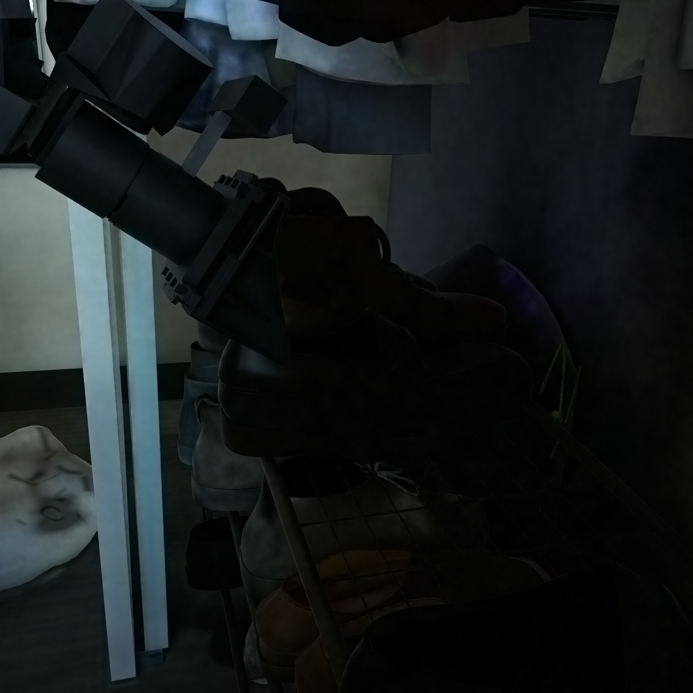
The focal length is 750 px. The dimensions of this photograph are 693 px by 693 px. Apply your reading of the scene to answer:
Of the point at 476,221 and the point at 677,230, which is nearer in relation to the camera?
the point at 677,230

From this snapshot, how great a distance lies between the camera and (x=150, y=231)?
47.7 centimetres

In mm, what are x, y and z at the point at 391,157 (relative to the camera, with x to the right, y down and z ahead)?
(104, -434, 1717)

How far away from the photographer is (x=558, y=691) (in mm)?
393

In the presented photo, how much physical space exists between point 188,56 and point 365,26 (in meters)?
0.166

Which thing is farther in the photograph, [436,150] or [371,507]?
[436,150]

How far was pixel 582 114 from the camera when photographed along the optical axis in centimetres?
103.5

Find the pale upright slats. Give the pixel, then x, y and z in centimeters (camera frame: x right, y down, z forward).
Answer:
(140, 383), at (-25.2, 4.5, 91.5)

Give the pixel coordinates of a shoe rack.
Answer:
(323,605)

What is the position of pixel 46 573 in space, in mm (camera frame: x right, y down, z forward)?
(-498, 377, 1240)

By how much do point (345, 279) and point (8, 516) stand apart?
81.4cm

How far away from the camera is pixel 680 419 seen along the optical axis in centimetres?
89.7

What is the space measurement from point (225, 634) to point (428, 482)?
1.273 ft

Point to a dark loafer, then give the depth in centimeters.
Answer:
[345, 383], 63.1 centimeters

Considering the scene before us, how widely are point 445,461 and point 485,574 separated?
1.250 feet

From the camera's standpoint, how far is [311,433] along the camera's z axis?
0.634 metres

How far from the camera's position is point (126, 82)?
1.410 feet

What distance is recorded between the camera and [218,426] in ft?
2.799

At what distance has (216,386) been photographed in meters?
1.004

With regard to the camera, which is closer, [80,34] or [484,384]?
[80,34]
